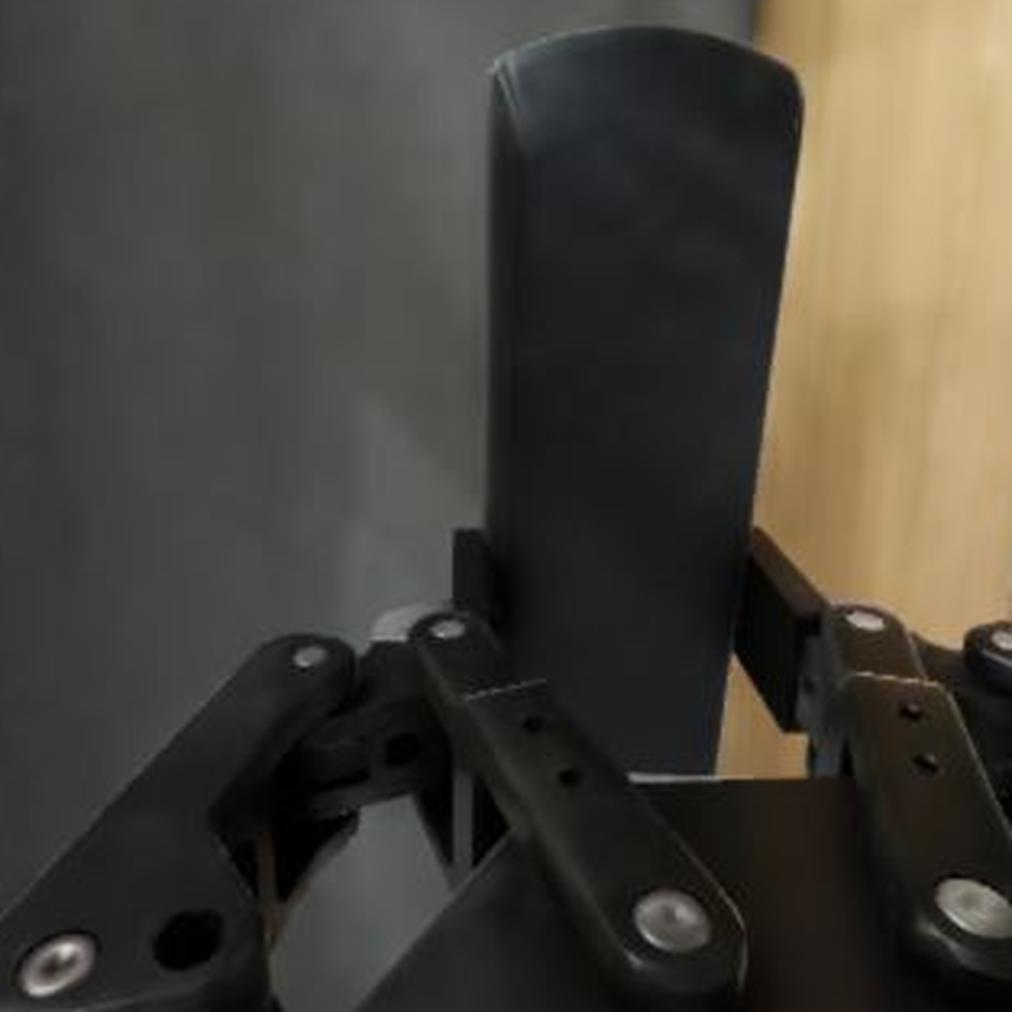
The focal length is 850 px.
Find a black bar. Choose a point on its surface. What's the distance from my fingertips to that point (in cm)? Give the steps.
Where the fingertips would meet: pixel (604, 572), depth: about 17.0 cm
Black bar: pixel (577, 344), depth: about 13.3 cm
Forward = object depth - fingertip depth = 13.3 - 17.0 = -3.7 cm
Right of the fingertips: about -0.8 cm
Down from the fingertips: about -4.2 cm
Straight-line distance = sqrt(forward^2 + right^2 + down^2) = sqrt((-3.7)^2 + (-0.8)^2 + (-4.2)^2) = 5.7 cm
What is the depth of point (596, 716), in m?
0.160
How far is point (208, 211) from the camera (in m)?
0.330
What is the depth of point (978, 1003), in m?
0.065
